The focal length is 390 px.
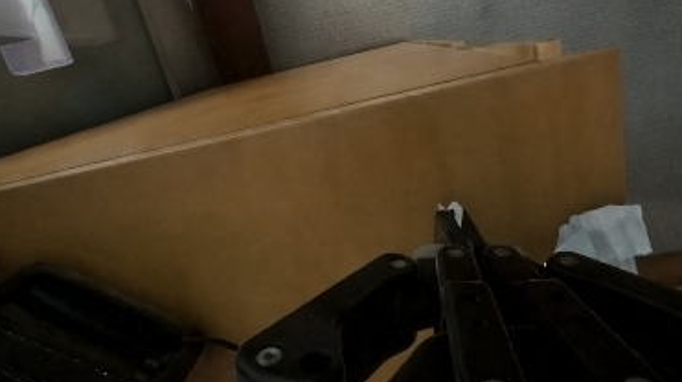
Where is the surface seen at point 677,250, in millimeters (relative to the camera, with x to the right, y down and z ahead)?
(894, 158, 965)

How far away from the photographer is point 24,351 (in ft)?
0.594

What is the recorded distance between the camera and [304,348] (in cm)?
8.5

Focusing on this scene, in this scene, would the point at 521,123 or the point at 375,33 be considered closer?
the point at 521,123

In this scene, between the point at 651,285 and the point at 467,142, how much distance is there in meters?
0.099

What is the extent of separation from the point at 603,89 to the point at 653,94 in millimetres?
924

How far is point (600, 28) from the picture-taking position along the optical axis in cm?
80.5

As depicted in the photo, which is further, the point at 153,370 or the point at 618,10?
the point at 618,10

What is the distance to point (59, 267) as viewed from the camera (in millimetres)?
217

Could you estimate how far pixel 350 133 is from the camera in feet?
0.606

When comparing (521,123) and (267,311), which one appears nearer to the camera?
(521,123)

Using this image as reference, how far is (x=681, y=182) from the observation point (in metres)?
0.902

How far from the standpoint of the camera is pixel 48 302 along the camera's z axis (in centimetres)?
19.6

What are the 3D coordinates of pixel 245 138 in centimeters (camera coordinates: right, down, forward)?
(-4.5, -2.5, 19.0)

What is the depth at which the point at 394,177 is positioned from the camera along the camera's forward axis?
190 millimetres

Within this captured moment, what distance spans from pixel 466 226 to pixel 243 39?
891 millimetres

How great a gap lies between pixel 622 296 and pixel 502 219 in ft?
0.316
